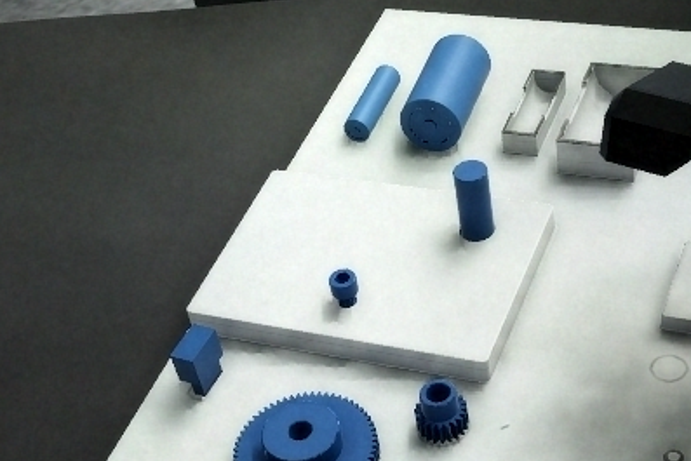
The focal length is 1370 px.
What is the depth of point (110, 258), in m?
0.712
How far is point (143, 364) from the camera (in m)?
0.656
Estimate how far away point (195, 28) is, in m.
0.845
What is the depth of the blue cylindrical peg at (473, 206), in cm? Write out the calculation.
Physical span: about 4.0 cm
Edges: (468, 160), (478, 241)
Span in pixels = sqrt((478 - 468)^2 + (241 - 160)^2) = 82 px
Distance from the camera = focal length * physical span / span in pixels = 1370 * 4.0 / 82 = 66.8 cm
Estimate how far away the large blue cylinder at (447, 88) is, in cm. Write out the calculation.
Physical span: about 6.6 cm
Edges: (419, 146), (473, 38)
Span in pixels = sqrt((473 - 419)^2 + (146 - 38)^2) = 121 px
Distance from the camera = focal length * physical span / span in pixels = 1370 * 6.6 / 121 = 74.7 cm
